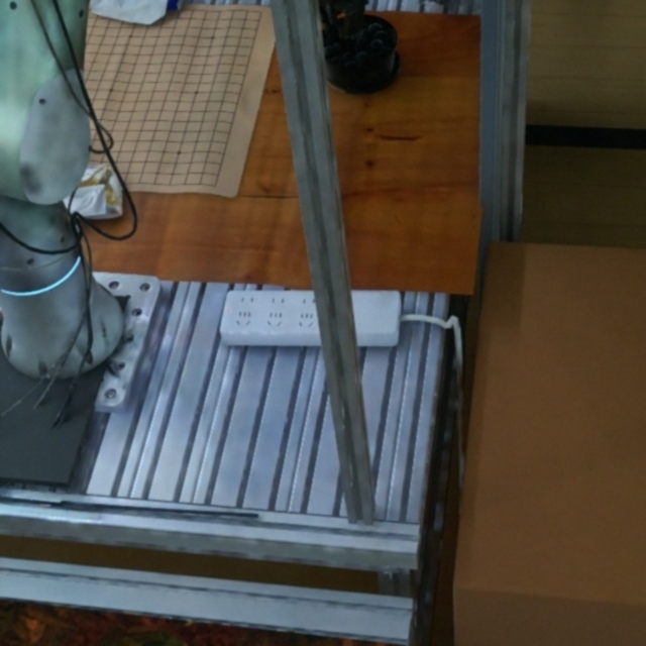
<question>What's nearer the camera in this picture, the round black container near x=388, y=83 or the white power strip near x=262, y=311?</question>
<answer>white power strip</answer>
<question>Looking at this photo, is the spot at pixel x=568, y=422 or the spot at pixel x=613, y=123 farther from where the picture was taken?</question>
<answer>spot at pixel x=613, y=123</answer>
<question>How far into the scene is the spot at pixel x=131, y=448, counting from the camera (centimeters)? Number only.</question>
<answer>161</answer>
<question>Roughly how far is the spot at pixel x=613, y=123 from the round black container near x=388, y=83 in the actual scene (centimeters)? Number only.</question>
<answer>114</answer>
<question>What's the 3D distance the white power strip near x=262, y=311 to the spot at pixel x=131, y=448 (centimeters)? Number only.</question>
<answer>25</answer>
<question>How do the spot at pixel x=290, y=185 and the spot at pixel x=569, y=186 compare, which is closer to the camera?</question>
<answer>spot at pixel x=290, y=185</answer>
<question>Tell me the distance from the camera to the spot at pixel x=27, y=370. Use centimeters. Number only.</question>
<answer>166</answer>
